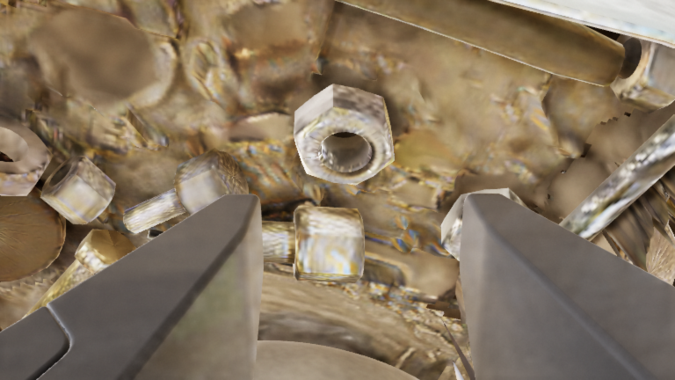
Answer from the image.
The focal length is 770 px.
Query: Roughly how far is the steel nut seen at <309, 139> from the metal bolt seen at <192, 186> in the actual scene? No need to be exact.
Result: ~0.02 metres
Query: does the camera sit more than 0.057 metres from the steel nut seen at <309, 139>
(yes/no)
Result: yes
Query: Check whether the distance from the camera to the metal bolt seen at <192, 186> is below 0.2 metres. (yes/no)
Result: yes
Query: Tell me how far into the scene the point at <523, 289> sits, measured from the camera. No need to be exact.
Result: ~0.07 metres
